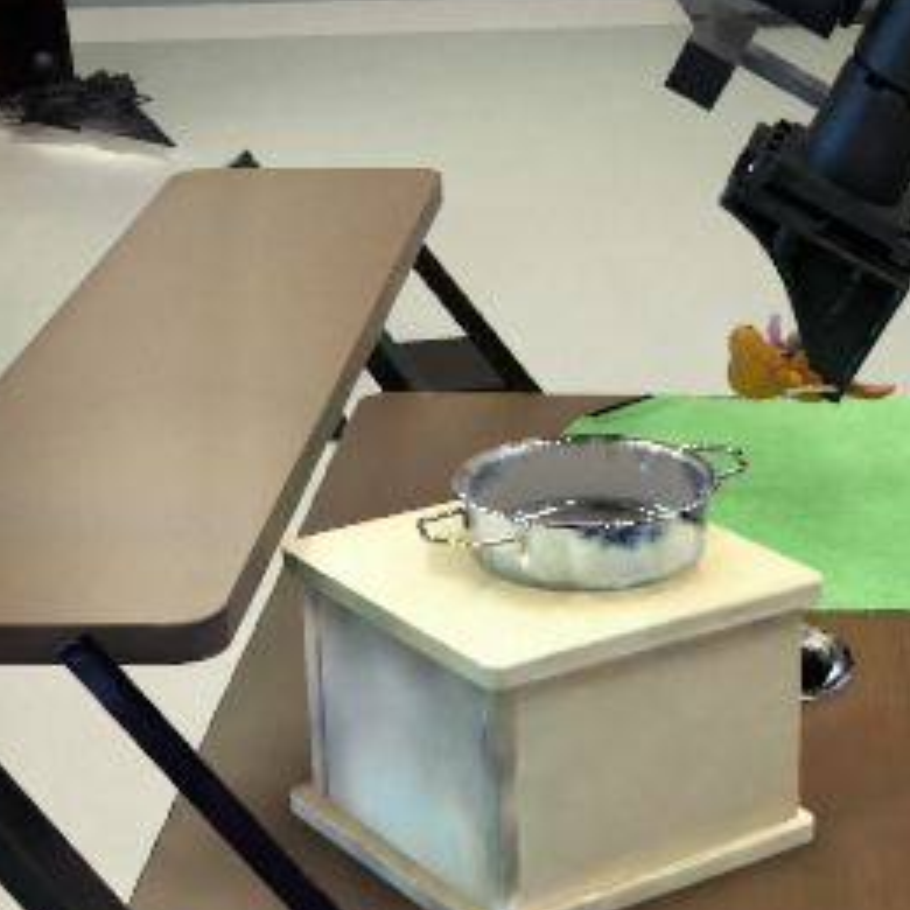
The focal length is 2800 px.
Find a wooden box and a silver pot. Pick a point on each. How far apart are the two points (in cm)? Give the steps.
Wooden box: at (617, 792), depth: about 100.8 cm
Silver pot: at (575, 481), depth: about 108.6 cm
Offset in the image plane: about 11.8 cm
Depth offset = 108.6 - 100.8 = 7.8 cm
Total distance = sqrt(offset in the image plane^2 + depth offset^2) = sqrt(11.8^2 + 7.8^2) = 14.1 cm
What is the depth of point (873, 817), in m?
1.094
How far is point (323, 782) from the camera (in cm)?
108.4
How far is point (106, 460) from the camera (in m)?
1.095
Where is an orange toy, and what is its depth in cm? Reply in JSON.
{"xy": [750, 379], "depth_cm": 137.4}
